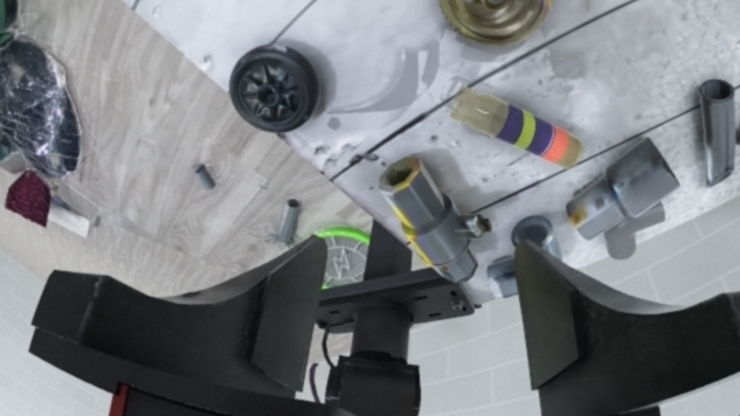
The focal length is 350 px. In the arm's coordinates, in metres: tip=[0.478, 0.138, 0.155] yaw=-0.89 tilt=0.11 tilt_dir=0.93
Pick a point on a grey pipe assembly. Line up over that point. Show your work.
Grey pipe assembly: pixel (399, 188)
Going straight down, the gripper lands at: (425, 118)
Error right in the picture ~ -0.015 m
Error up in the picture ~ -0.028 m
Picture right, in the arm's axes = (cos(yaw), sin(yaw)) = (cos(-0.89), sin(-0.89)) = (0.629, -0.777)
Picture up, in the arm's axes = (-sin(yaw), cos(yaw)) = (0.777, 0.629)
Move = error right * picture right + error up * picture up = -0.015 * (0.629, -0.777) + (-0.028) * (0.777, 0.629) = (-0.031, -0.006) m
Target = tip + move = (0.478, 0.138) + (-0.031, -0.006) = (0.447, 0.132) m
Distance to move = sqrt((-0.031)**2 + (-0.006)**2) = 0.032 m
Lined up already (within 0.02 m)? 0.032 >= 0.02, so no
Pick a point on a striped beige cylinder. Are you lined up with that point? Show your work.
Striped beige cylinder: pixel (467, 110)
Going straight down, the gripper lands at: (425, 118)
Error right in the picture ~ 0.024 m
Error up in the picture ~ 0.020 m
Picture right, in the arm's axes = (cos(yaw), sin(yaw)) = (cos(-0.89), sin(-0.89)) = (0.629, -0.777)
Picture up, in the arm's axes = (-sin(yaw), cos(yaw)) = (0.777, 0.629)
Move = error right * picture right + error up * picture up = 0.024 * (0.629, -0.777) + 0.020 * (0.777, 0.629) = (0.031, -0.006) m
Target = tip + move = (0.478, 0.138) + (0.031, -0.006) = (0.509, 0.132) m
Distance to move = sqrt(0.031**2 + (-0.006)**2) = 0.032 m
Lined up (within 0.02 m)? 0.032 >= 0.02, so no
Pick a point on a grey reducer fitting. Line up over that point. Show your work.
Grey reducer fitting: pixel (599, 205)
Going straight down, the gripper lands at: (425, 118)
Error right in the picture ~ 0.120 m
Error up in the picture ~ -0.037 m
Picture right, in the arm's axes = (cos(yaw), sin(yaw)) = (cos(-0.89), sin(-0.89)) = (0.629, -0.777)
Picture up, in the arm's axes = (-sin(yaw), cos(yaw)) = (0.777, 0.629)
Move = error right * picture right + error up * picture up = 0.120 * (0.629, -0.777) + (-0.037) * (0.777, 0.629) = (0.047, -0.117) m
Target = tip + move = (0.478, 0.138) + (0.047, -0.117) = (0.525, 0.021) m
Distance to move = sqrt(0.047**2 + (-0.117)**2) = 0.126 m
Lined up already (within 0.02 m)? 0.126 >= 0.02, so no
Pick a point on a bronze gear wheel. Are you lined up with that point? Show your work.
Bronze gear wheel: pixel (496, 18)
Going straight down, the gripper lands at: (425, 118)
Error right in the picture ~ 0.036 m
Error up in the picture ~ 0.070 m
Picture right, in the arm's axes = (cos(yaw), sin(yaw)) = (cos(-0.89), sin(-0.89)) = (0.629, -0.777)
Picture up, in the arm's axes = (-sin(yaw), cos(yaw)) = (0.777, 0.629)
Move = error right * picture right + error up * picture up = 0.036 * (0.629, -0.777) + 0.070 * (0.777, 0.629) = (0.077, 0.016) m
Target = tip + move = (0.478, 0.138) + (0.077, 0.016) = (0.555, 0.154) m
Distance to move = sqrt(0.077**2 + 0.016**2) = 0.079 m
Lined up (within 0.02 m)? 0.079 >= 0.02, so no
